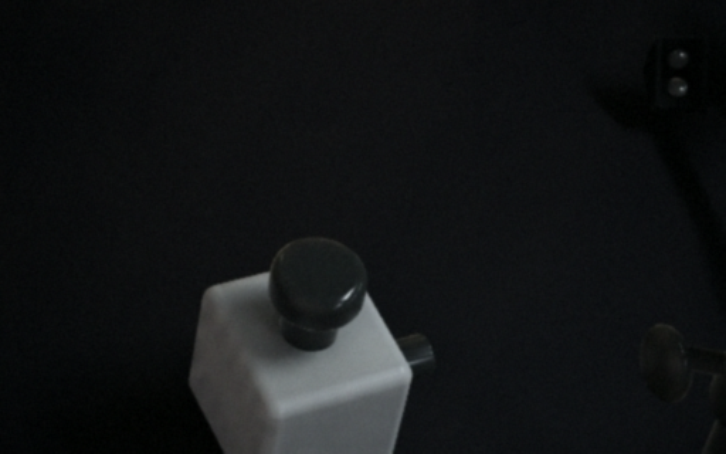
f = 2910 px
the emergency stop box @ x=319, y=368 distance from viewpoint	126 cm
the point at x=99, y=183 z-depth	142 cm
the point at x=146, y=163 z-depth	144 cm
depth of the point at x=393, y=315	140 cm
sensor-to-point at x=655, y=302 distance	143 cm
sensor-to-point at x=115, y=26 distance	150 cm
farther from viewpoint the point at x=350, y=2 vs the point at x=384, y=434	the point at x=350, y=2
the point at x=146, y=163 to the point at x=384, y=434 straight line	22 cm
